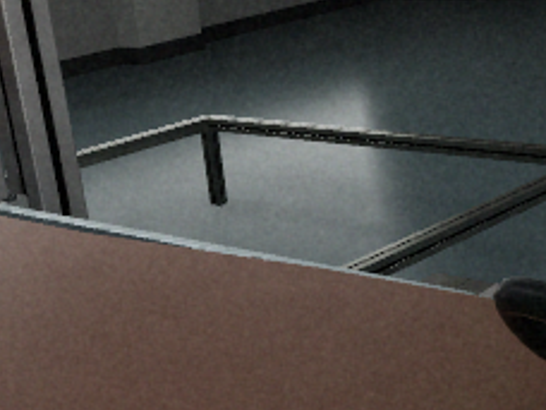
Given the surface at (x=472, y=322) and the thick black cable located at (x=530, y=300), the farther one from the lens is the surface at (x=472, y=322).
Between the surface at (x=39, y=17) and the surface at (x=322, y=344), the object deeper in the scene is the surface at (x=39, y=17).
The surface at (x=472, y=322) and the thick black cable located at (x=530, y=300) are 15 centimetres apart.
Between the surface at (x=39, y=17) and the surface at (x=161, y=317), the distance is 36 centimetres.
